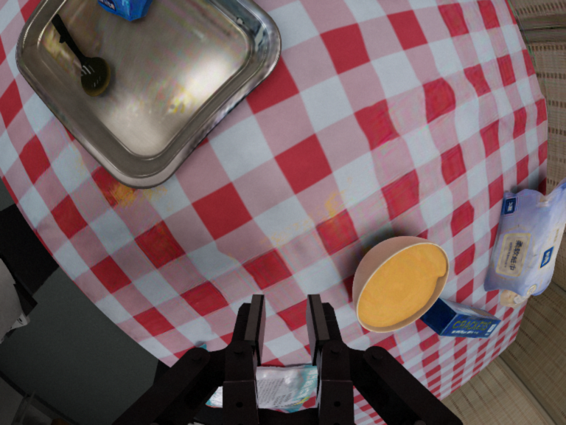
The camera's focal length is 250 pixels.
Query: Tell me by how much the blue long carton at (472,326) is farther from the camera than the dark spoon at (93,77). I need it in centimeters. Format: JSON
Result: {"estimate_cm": 16.4}
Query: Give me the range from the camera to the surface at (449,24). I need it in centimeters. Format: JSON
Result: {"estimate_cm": 19.5}
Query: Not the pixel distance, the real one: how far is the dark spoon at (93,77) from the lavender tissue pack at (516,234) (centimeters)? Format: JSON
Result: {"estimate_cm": 59.5}
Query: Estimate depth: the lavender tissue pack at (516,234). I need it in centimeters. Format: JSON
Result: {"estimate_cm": 29.0}
